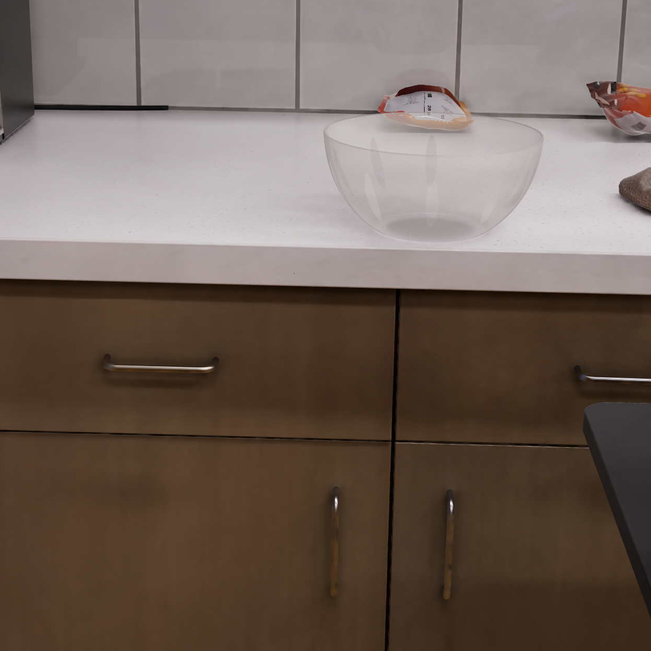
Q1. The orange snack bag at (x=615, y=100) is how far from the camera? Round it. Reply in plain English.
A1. The distance between the camera and the orange snack bag at (x=615, y=100) comes out to 177 centimeters.

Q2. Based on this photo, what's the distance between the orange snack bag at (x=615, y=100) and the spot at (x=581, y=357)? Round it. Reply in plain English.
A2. A straight line from the orange snack bag at (x=615, y=100) to the spot at (x=581, y=357) would be 49 centimeters long.

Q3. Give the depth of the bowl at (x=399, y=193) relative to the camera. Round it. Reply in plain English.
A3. The distance between the camera and the bowl at (x=399, y=193) comes out to 130 centimeters.

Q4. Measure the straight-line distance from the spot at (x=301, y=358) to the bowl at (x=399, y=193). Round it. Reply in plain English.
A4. Going straight from the spot at (x=301, y=358) to the bowl at (x=399, y=193) covers 19 centimeters.

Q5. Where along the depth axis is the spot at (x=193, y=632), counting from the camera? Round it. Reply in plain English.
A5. The distance from the camera to the spot at (x=193, y=632) is 150 centimeters.

